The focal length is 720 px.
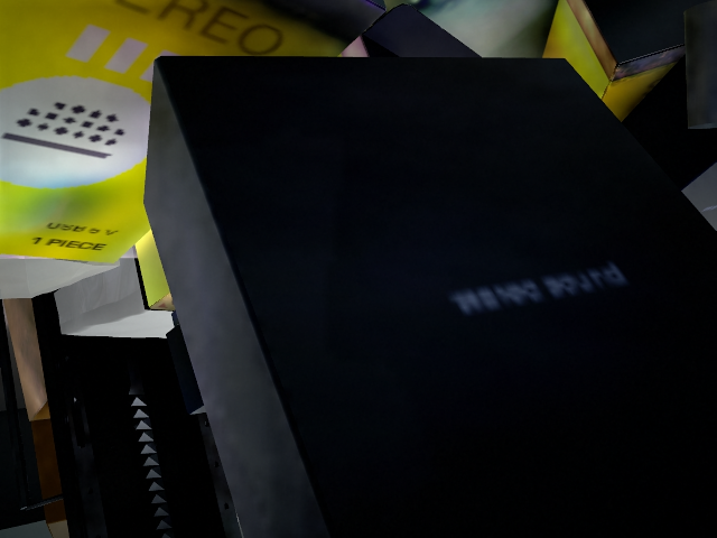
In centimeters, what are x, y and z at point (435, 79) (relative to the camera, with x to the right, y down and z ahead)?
(2.0, -5.0, 19.0)

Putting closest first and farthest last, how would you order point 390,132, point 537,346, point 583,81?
point 537,346 < point 390,132 < point 583,81

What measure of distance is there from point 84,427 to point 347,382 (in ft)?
1.905

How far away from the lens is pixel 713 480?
128mm

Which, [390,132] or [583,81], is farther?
[583,81]

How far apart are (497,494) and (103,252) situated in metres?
0.251

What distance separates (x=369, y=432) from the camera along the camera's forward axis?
116 millimetres

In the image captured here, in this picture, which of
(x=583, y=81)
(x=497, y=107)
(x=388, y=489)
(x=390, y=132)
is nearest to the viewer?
(x=388, y=489)

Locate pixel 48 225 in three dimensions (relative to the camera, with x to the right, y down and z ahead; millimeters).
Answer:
(-124, -17, 288)

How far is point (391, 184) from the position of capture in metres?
0.157

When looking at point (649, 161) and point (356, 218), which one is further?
point (649, 161)

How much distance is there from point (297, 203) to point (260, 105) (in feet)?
0.101

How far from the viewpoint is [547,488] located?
0.118m

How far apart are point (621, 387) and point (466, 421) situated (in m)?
0.035

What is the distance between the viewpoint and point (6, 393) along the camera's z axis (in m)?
0.689

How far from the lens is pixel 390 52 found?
0.344 meters

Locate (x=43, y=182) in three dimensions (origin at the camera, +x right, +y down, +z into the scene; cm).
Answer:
(-11.4, -3.1, 26.0)

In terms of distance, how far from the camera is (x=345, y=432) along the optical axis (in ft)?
0.376

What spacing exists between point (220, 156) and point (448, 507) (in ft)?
0.270

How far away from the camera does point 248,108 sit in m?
0.161

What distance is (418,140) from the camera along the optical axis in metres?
0.171

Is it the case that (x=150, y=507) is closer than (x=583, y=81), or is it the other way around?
(x=583, y=81)

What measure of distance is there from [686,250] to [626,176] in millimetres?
25
